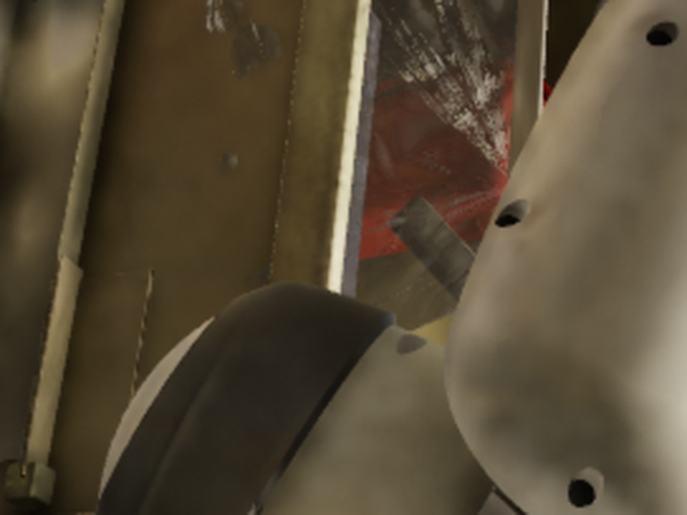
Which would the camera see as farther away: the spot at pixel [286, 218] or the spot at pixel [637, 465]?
the spot at pixel [286, 218]
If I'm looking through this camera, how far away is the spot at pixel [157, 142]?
about 855 mm
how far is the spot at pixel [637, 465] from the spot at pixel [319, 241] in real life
about 371 mm
